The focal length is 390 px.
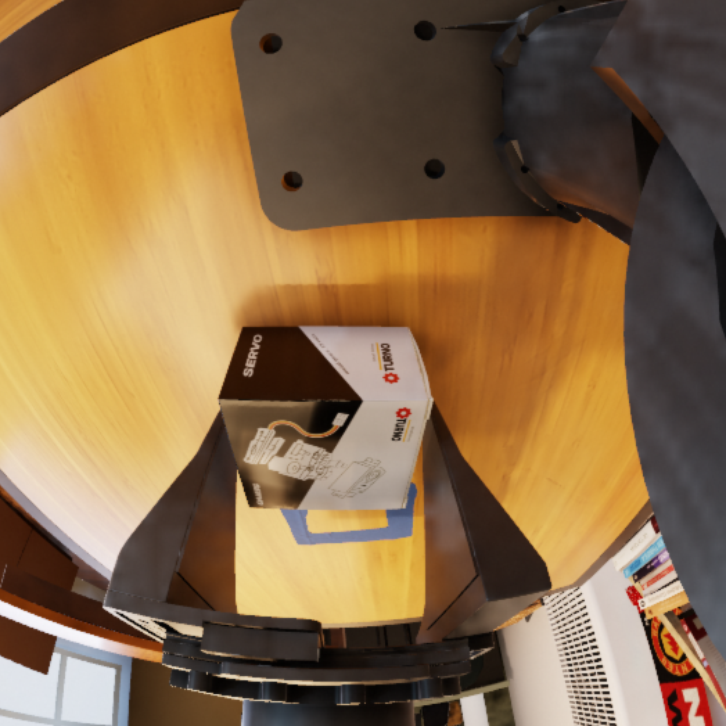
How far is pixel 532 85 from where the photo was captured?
0.220ft

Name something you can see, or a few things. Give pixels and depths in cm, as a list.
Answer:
- book (617, 561): 58.3 cm

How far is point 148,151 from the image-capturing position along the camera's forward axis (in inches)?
3.57

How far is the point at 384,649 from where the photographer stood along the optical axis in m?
0.079

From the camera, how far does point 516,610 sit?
96mm

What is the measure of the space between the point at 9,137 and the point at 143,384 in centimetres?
11.5

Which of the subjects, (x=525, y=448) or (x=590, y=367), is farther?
(x=525, y=448)

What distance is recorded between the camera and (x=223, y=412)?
10.5 cm

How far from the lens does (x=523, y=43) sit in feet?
0.222

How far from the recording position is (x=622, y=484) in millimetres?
227

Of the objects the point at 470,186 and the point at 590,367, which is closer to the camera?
the point at 470,186

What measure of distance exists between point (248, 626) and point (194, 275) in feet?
0.352

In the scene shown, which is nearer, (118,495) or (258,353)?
(258,353)

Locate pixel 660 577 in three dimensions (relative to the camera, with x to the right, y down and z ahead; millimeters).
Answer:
(525, 371, 460)

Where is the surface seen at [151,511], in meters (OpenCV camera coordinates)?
(-0.063, 0.045, 0.097)

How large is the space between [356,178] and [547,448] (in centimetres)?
16.6

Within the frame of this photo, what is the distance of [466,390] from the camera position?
15.7 cm

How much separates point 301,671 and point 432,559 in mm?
74
